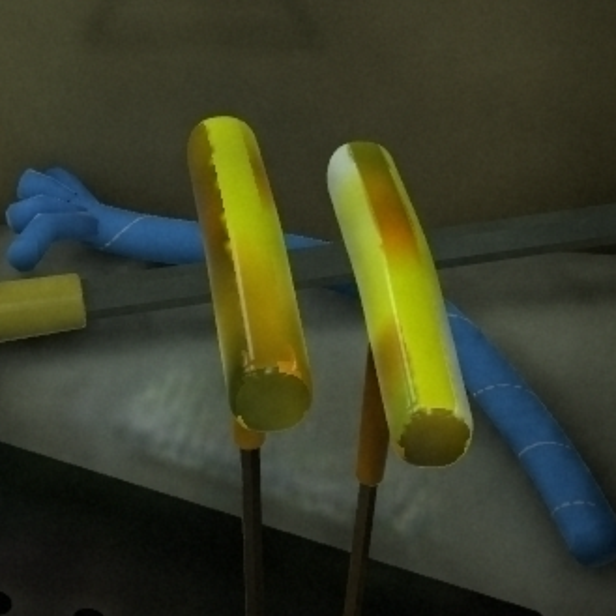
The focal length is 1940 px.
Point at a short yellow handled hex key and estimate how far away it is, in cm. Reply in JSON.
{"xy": [248, 227], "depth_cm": 29.8}
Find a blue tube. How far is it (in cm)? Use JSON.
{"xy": [583, 515], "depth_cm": 41.2}
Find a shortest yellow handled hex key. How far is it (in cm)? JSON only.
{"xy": [431, 425], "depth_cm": 27.9}
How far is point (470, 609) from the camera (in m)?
0.38
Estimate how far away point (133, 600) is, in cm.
36.2
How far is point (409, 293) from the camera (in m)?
0.30
